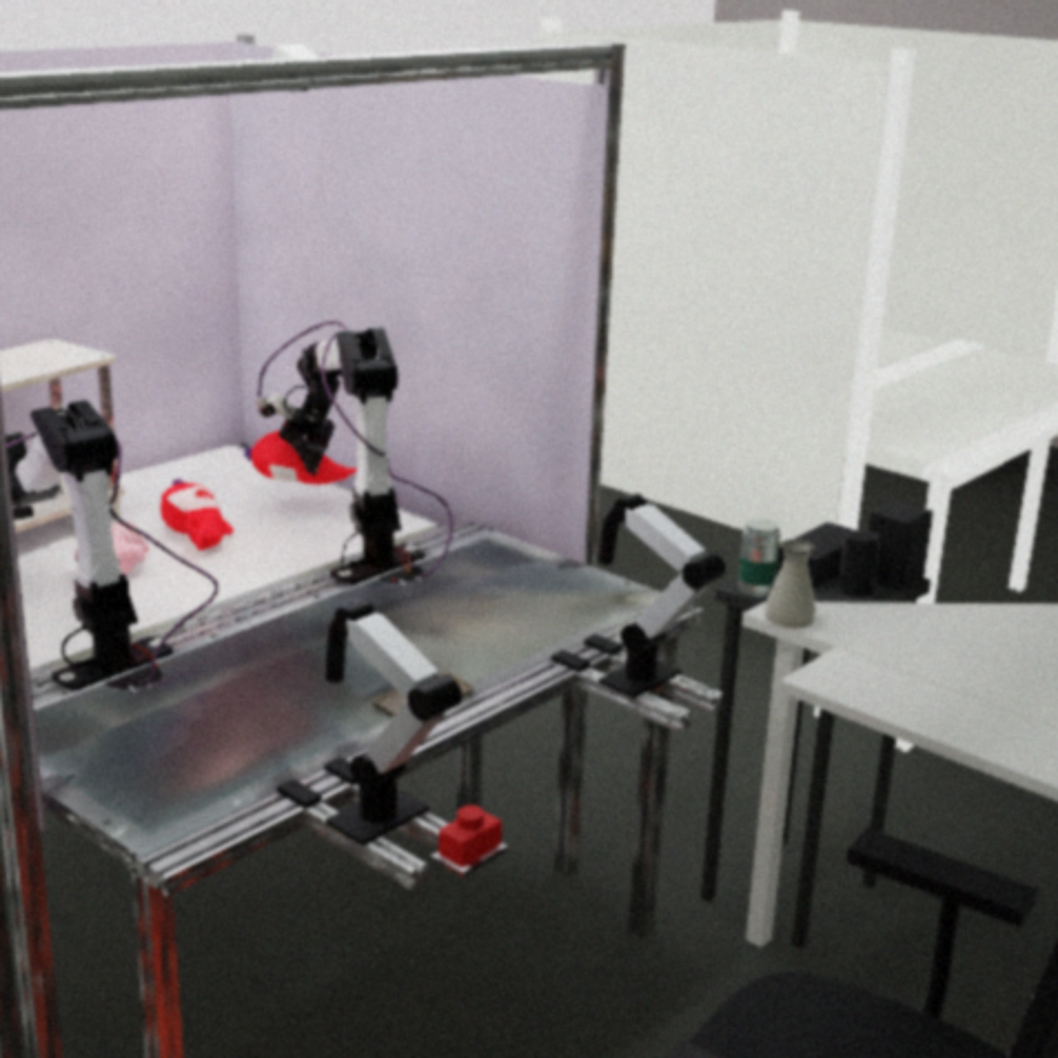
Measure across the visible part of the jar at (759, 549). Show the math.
Actual size ≈ 15.1 cm
Endpoints: (755, 596), (762, 519)
Size in pixels = √((762 - 755)² + (596 - 519)²) = 77 px
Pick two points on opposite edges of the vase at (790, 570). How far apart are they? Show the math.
Actual size ≈ 16.5 cm
Endpoints: (790, 539), (790, 627)
Size in pixels = 627 - 539 = 88 px
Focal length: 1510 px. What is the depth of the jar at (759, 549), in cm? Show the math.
Depth = focal length · actual size / size in pixels = 1510 · 15.1 / 77 = 296.1 cm
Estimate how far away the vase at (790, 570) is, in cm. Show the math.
Depth = focal length · actual size / size in pixels = 1510 · 16.5 / 88 = 283.1 cm
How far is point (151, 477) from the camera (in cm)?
340.2
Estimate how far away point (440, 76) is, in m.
2.376
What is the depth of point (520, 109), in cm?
283.4
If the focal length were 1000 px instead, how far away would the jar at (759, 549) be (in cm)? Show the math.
Depth = focal length · actual size / size in pixels = 1000 · 15.1 / 77 = 196.1 cm
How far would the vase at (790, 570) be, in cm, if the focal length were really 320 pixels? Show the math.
Depth = focal length · actual size / size in pixels = 320 · 16.5 / 88 = 60.0 cm
